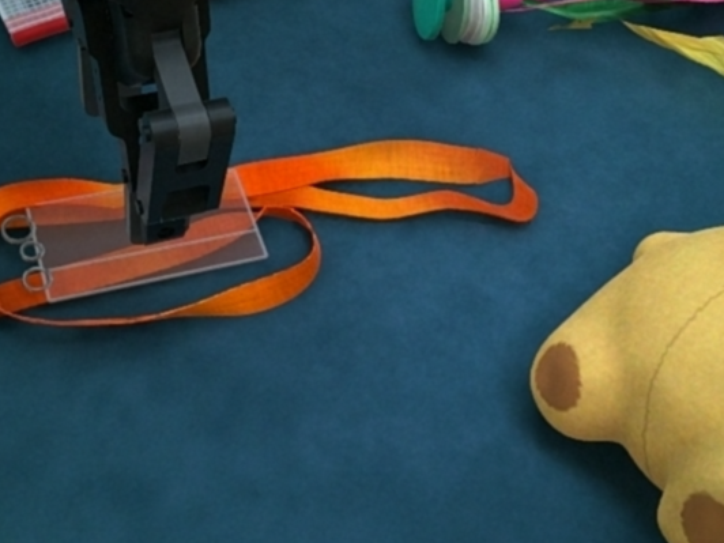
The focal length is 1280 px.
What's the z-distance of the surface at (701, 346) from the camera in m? 0.430 metres
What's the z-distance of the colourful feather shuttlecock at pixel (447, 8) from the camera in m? 0.596 metres
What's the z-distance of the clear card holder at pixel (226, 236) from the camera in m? 0.523 metres
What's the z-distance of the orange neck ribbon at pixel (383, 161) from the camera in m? 0.562 metres
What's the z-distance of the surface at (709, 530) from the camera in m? 0.413 metres
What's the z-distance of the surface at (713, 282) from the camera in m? 0.446 metres
